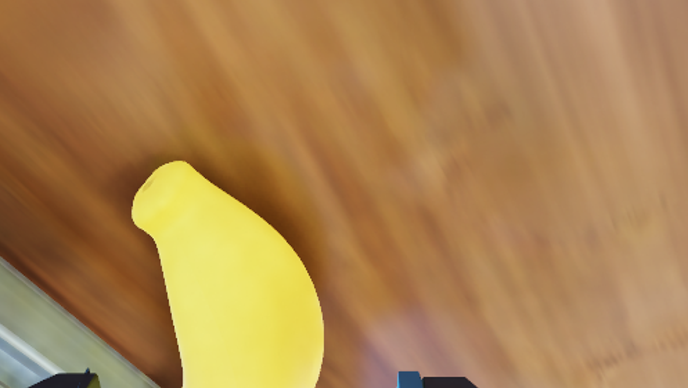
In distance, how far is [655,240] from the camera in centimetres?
11.8

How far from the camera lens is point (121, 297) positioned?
12.9 centimetres

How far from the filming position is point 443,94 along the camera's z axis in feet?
0.317

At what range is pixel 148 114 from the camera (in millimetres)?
98

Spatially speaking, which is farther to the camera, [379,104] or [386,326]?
[386,326]

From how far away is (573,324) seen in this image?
0.441ft

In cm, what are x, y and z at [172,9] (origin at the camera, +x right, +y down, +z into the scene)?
(-2.7, -2.9, 8.6)

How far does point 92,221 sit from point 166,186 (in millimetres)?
29

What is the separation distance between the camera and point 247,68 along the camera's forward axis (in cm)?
9.3

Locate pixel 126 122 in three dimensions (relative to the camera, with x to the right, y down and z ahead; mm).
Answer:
(-39, -13, 100)

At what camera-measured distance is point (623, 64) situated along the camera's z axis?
0.093m

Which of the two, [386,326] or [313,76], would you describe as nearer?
[313,76]

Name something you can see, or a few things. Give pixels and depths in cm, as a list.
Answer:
- yellow banana (262, 354): 9.9 cm

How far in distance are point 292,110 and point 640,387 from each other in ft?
0.380

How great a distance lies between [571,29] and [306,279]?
2.46 inches

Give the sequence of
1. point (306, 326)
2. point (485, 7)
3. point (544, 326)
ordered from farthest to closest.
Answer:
point (544, 326), point (306, 326), point (485, 7)

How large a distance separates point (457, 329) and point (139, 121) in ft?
0.280

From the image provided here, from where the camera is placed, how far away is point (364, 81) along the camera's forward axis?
3.73 inches
